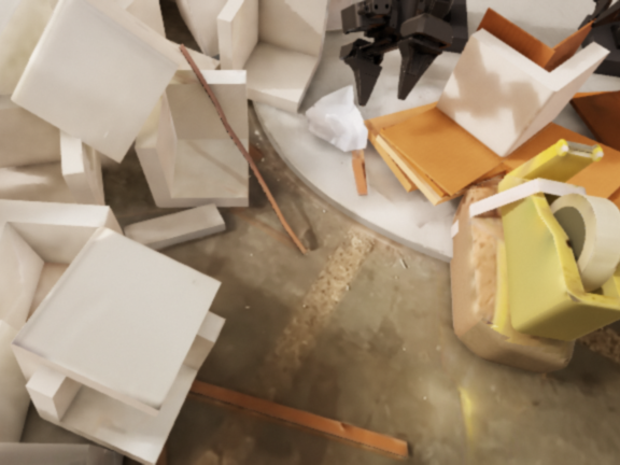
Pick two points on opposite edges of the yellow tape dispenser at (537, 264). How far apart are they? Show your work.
Real span ≈ 28.4 cm
Edge pixels: (521, 164), (554, 371)
Apparent span = √((554 - 521)² + (371 - 164)²) = 210 px
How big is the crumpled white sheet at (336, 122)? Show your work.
Real span ≈ 10.3 cm
Edge pixels: (309, 132), (361, 115)
Apparent span = √((361 - 309)² + (132 - 115)²) = 55 px
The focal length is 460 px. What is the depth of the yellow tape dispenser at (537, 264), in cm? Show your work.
Depth = focal length · real span / apparent span = 460 · 28.4 / 210 = 62.2 cm
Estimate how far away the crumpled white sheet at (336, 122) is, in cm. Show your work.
Depth = focal length · real span / apparent span = 460 · 10.3 / 55 = 86.1 cm
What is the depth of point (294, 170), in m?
0.81
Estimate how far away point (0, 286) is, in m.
0.58
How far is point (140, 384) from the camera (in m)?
0.45
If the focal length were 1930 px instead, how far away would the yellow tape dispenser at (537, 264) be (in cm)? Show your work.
Depth = focal length · real span / apparent span = 1930 · 28.4 / 210 = 261.0 cm
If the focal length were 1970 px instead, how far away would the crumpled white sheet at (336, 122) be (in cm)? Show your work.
Depth = focal length · real span / apparent span = 1970 · 10.3 / 55 = 368.9 cm
